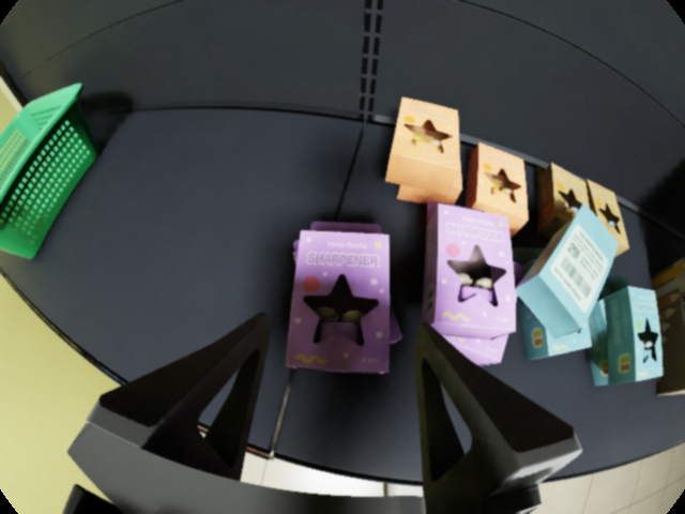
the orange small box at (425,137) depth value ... 9 inches
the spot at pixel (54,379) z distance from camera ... 24 inches
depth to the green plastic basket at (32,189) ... 7 inches
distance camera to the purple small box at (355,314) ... 6 inches
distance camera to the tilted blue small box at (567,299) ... 6 inches
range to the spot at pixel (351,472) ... 6 inches
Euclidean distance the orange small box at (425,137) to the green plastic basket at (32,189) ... 18 inches
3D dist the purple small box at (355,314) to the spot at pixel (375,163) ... 7 inches
